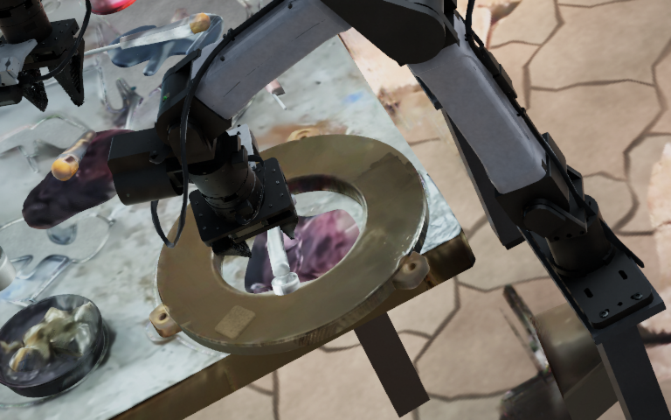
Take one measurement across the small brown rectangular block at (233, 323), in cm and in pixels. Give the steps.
True size ≈ 4.0 cm
Opposite edges: (223, 335), (247, 309)
Size in pixels = √((247 − 223)² + (335 − 309)²) = 35 px
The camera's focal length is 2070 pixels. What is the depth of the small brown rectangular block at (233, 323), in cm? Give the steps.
Depth = focal length × true size ÷ size in pixels = 2070 × 4.0 ÷ 35 = 236.6 cm
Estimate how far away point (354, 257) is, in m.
2.277
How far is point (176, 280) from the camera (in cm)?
235.6
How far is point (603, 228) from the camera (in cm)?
212.6
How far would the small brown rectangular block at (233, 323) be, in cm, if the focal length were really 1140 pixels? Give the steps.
Depth = focal length × true size ÷ size in pixels = 1140 × 4.0 ÷ 35 = 130.3 cm
